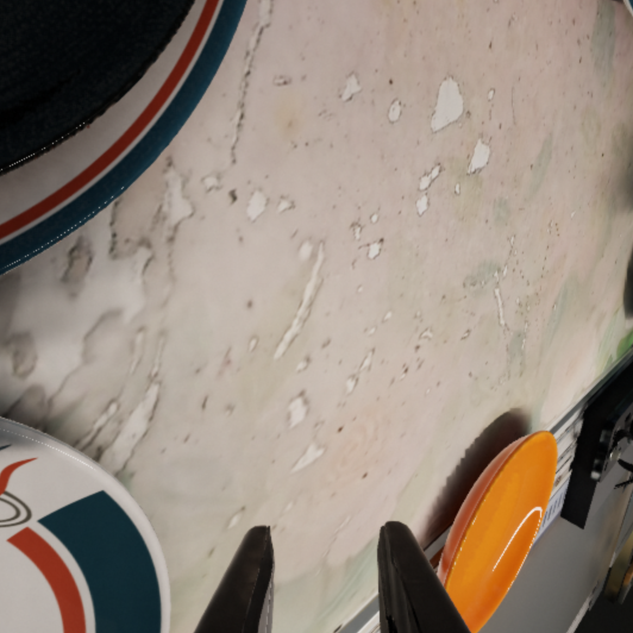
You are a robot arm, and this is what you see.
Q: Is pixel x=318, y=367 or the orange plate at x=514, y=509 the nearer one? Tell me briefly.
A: Pixel x=318, y=367 sits closer.
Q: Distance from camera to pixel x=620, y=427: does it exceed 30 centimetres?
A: yes
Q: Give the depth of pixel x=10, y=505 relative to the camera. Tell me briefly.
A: It's roughly 11.5 centimetres from the lens.
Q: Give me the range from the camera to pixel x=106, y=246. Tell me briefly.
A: Its depth is about 12.2 centimetres.
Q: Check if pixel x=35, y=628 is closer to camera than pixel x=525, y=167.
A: yes
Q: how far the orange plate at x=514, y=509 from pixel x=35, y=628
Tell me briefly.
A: Approximately 35.2 centimetres.
